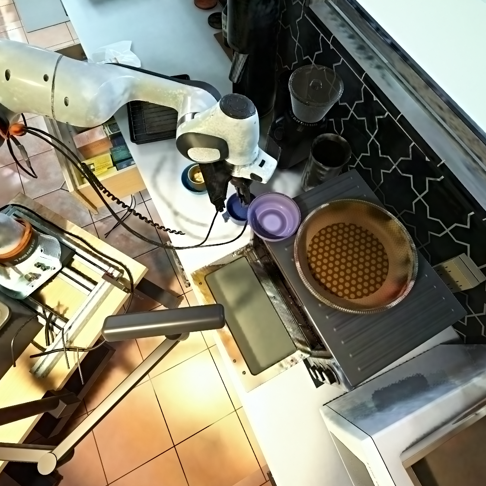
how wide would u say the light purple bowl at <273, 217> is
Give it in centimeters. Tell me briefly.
Best guess: 11.8 cm.
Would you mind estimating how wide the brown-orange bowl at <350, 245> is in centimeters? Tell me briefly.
Around 25.1 cm, I'd say.
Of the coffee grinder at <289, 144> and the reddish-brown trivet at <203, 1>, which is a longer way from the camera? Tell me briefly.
the reddish-brown trivet
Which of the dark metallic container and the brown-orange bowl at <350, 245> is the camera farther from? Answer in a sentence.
The more distant is the dark metallic container.
